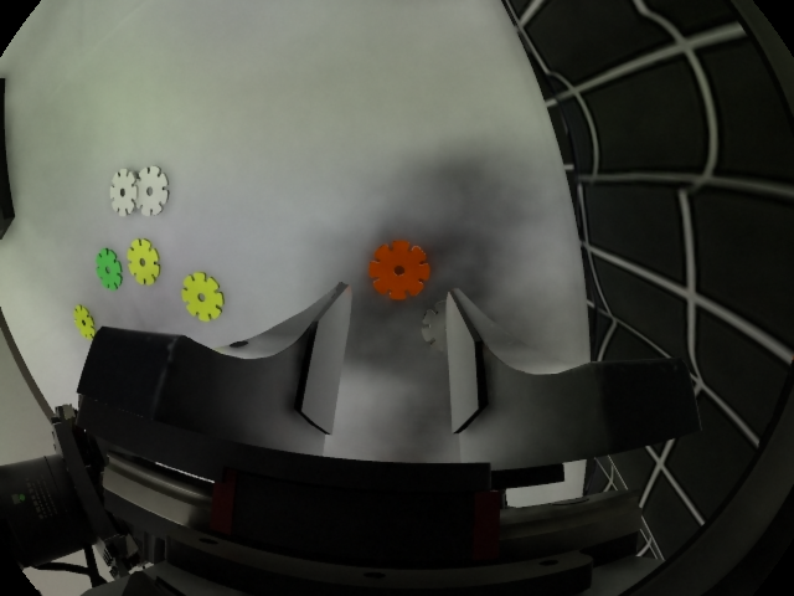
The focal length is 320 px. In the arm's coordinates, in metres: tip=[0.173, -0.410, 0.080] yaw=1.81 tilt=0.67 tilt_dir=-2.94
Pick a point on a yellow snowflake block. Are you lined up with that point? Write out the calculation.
Yellow snowflake block: at (144, 275)
Where the gripper would land if it went straight down: (397, 267)
Offset right in the picture ≈ -0.169 m
Offset up in the picture ≈ -0.007 m
Picture right, in the arm's axes = (cos(yaw), sin(yaw)) = (cos(1.81), sin(1.81)) = (-0.237, 0.972)
Picture up, in the arm's axes = (-sin(yaw), cos(yaw)) = (-0.972, -0.237)
Move = offset right × picture right + offset up × picture up = -0.169 × (-0.237, 0.972) + (-0.007) × (-0.972, -0.237) = (0.047, -0.163) m
New position = tip + move = (0.173, -0.410) + (0.047, -0.163) = (0.220, -0.573) m
Length of the move = √(0.047² + (-0.163)²) = 0.170 m
Lined up (within 0.02 m)? 0.170 ≥ 0.02, so no
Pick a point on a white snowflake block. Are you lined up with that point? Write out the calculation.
White snowflake block: at (156, 205)
Where the gripper would land if it went straight down: (397, 267)
Offset right in the picture ≈ -0.149 m
Offset up in the picture ≈ 0.037 m
Picture right, in the arm's axes = (cos(yaw), sin(yaw)) = (cos(1.81), sin(1.81)) = (-0.237, 0.972)
Picture up, in the arm's axes = (-sin(yaw), cos(yaw)) = (-0.972, -0.237)
Move = offset right × picture right + offset up × picture up = -0.149 × (-0.237, 0.972) + 0.037 × (-0.972, -0.237) = (-0.001, -0.154) m
New position = tip + move = (0.173, -0.410) + (-0.001, -0.154) = (0.172, -0.564) m
Length of the move = √((-0.001)² + (-0.154)²) = 0.154 m
Lined up (within 0.02 m)? 0.154 ≥ 0.02, so no
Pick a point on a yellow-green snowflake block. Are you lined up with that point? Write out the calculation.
Yellow-green snowflake block: at (200, 287)
Where the gripper would land if it went straight down: (397, 267)
Offset right in the picture ≈ -0.120 m
Offset up in the picture ≈ -0.014 m
Picture right, in the arm's axes = (cos(yaw), sin(yaw)) = (cos(1.81), sin(1.81)) = (-0.237, 0.972)
Picture up, in the arm's axes = (-sin(yaw), cos(yaw)) = (-0.972, -0.237)
Move = offset right × picture right + offset up × picture up = -0.120 × (-0.237, 0.972) + (-0.014) × (-0.972, -0.237) = (0.042, -0.113) m
New position = tip + move = (0.173, -0.410) + (0.042, -0.113) = (0.215, -0.523) m
Length of the move = √(0.042² + (-0.113)²) = 0.121 m
Lined up (within 0.02 m)? 0.121 ≥ 0.02, so no
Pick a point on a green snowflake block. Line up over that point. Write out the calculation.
Green snowflake block: at (113, 277)
Where the gripper would land if it went straight down: (397, 267)
Offset right in the picture ≈ -0.205 m
Offset up in the picture ≈ -0.009 m
Picture right, in the arm's axes = (cos(yaw), sin(yaw)) = (cos(1.81), sin(1.81)) = (-0.237, 0.972)
Picture up, in the arm's axes = (-sin(yaw), cos(yaw)) = (-0.972, -0.237)
Move = offset right × picture right + offset up × picture up = -0.205 × (-0.237, 0.972) + (-0.009) × (-0.972, -0.237) = (0.057, -0.197) m
New position = tip + move = (0.173, -0.410) + (0.057, -0.197) = (0.230, -0.607) m
Length of the move = √(0.057² + (-0.197)²) = 0.205 m
Lined up already (within 0.02 m)? 0.205 ≥ 0.02, so no
